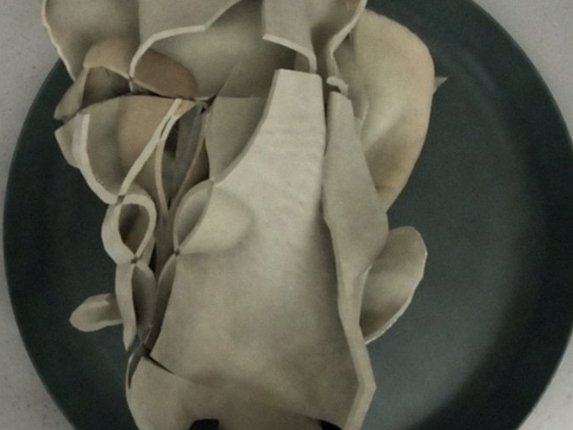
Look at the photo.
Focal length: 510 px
| the beige kitchen towel at [251, 231] z-depth | 3.7 inches |
| depth at the spot at [471, 295] | 8.3 inches |
| the spot at [471, 295] to the beige kitchen towel at [251, 231] dist | 5.9 inches |
| measured depth of the spot at [381, 281] | 4.6 inches |
| closer one (the spot at [475, 10], the spot at [274, 402]) | the spot at [274, 402] |
| straight-line distance the spot at [274, 402] to the spot at [475, 10] | 6.9 inches |
| Euclidean the spot at [261, 390]–the spot at [78, 365] | 6.2 inches |
| the spot at [381, 281] ↔ the spot at [505, 219] distance | 4.8 inches |
